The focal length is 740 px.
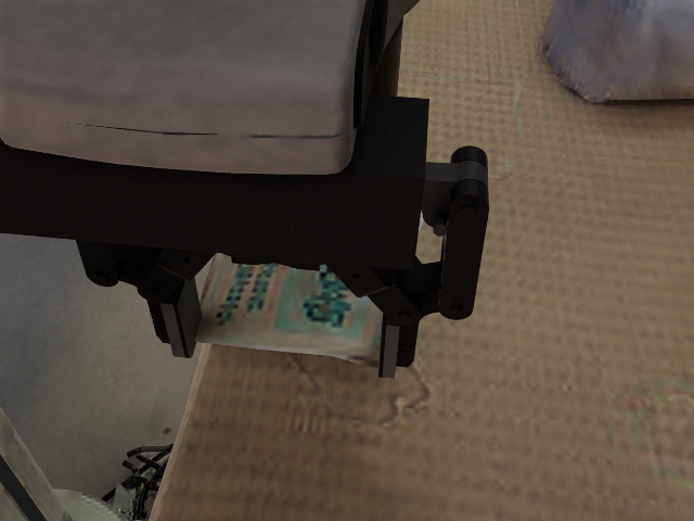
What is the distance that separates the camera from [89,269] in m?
0.267

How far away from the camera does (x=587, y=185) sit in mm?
472

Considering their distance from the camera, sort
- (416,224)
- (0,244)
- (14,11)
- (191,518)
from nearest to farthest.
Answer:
(14,11), (416,224), (191,518), (0,244)

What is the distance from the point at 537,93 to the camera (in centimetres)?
53.8

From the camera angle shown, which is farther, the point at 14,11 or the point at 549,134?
the point at 549,134

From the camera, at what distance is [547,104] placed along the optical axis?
0.529 meters

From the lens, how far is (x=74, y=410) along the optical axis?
113.0cm

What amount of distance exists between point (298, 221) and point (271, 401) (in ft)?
0.759

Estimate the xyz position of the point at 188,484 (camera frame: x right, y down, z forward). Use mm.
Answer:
(-72, 101, 333)

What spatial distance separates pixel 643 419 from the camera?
0.358 m

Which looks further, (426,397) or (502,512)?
(426,397)

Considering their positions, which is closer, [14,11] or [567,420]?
[14,11]

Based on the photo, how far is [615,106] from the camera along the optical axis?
1.734 feet

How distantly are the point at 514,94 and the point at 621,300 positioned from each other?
19.4 centimetres

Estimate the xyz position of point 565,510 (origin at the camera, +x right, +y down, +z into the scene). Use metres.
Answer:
(0.097, 0.111, 0.327)

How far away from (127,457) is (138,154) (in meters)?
1.042

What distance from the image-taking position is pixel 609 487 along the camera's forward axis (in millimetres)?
334

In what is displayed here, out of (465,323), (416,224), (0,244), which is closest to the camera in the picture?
(416,224)

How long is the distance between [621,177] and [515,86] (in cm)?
11.4

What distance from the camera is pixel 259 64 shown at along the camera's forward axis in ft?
0.383

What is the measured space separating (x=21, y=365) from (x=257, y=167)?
118.9cm

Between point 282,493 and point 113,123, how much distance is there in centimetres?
24.6

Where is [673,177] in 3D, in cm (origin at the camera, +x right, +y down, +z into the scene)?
(21.1, -5.4, 47.8)
